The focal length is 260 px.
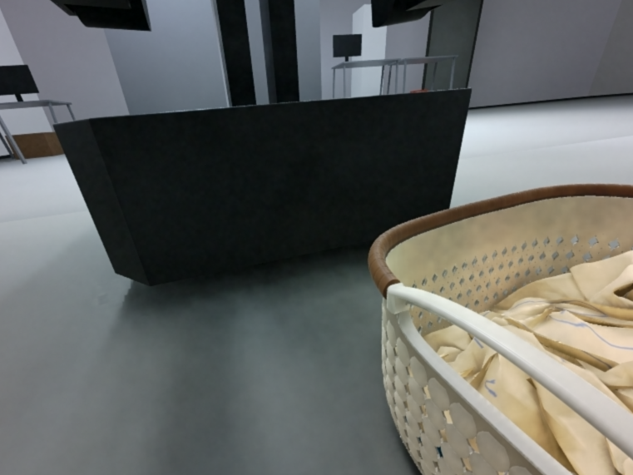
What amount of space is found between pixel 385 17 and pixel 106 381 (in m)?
0.670

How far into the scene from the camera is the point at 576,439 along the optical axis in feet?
0.468

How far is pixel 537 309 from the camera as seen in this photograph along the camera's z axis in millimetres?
240

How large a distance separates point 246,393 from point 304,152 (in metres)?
0.281

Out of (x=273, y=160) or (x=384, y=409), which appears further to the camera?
(x=273, y=160)

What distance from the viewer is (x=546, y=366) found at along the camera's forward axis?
76mm

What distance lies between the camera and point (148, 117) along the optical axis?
256mm

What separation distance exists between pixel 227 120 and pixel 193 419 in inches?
12.00

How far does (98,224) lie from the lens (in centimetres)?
31.6

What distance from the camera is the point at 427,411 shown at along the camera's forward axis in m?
0.142

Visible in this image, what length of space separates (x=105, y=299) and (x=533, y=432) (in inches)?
19.55

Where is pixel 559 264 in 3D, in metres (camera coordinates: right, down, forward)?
(0.240, 0.027, 0.298)

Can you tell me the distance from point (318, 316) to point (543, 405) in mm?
219

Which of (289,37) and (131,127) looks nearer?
(131,127)

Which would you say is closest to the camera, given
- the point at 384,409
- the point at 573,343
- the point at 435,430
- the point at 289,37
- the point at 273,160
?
the point at 435,430

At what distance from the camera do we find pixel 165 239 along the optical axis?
1.015ft

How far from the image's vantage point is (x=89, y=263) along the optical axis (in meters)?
0.469

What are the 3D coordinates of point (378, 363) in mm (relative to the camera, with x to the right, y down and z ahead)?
(58, 128, 275)

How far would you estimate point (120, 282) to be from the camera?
407 millimetres

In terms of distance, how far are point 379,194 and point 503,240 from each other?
176mm

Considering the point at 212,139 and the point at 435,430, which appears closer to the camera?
the point at 435,430

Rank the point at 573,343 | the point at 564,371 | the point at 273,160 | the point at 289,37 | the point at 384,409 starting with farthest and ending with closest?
the point at 289,37, the point at 273,160, the point at 384,409, the point at 573,343, the point at 564,371

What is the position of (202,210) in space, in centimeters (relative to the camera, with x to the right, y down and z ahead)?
(-15.0, -3.4, 31.4)
